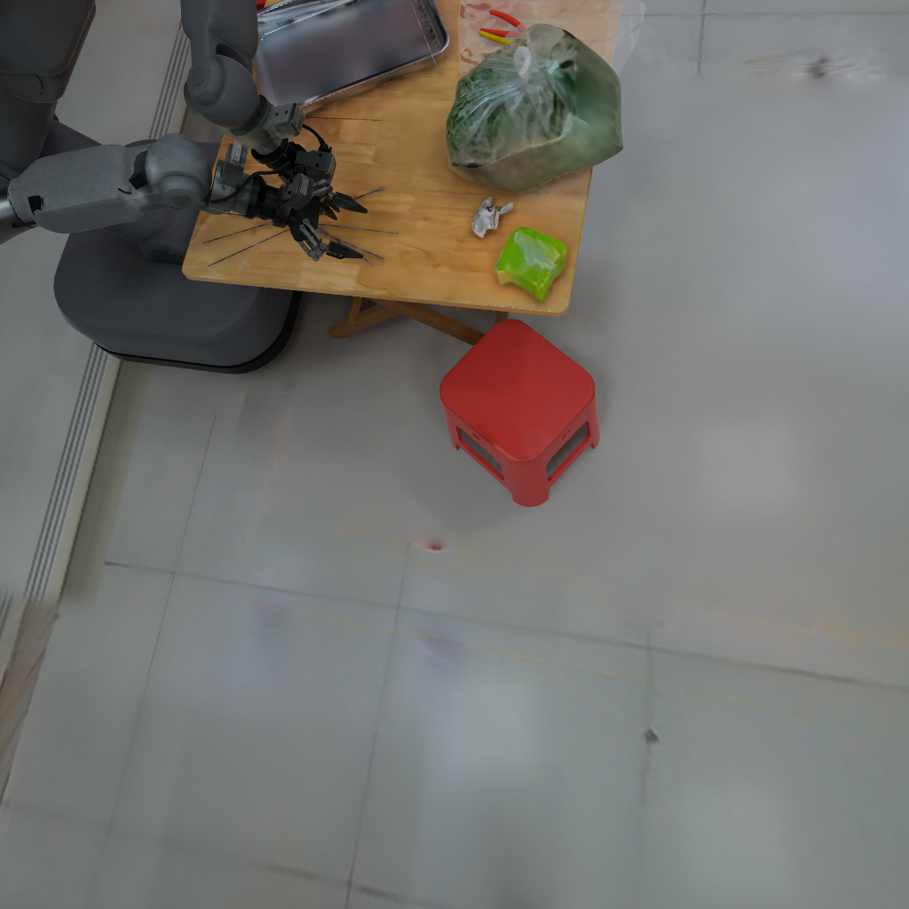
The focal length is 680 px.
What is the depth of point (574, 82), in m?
1.108
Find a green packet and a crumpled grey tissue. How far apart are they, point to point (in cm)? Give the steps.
Green packet: pixel (528, 265), depth ≈ 118.0 cm
Crumpled grey tissue: pixel (484, 223), depth ≈ 124.4 cm
Difference across the image ≈ 12.2 cm
Depth difference = 124.4 − 118.0 = 6.4 cm
Total distance = √(difference across the image² + depth difference²) = √(12.2² + 6.4²) = 13.8 cm
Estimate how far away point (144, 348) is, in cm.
175.4
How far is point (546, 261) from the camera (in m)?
1.172
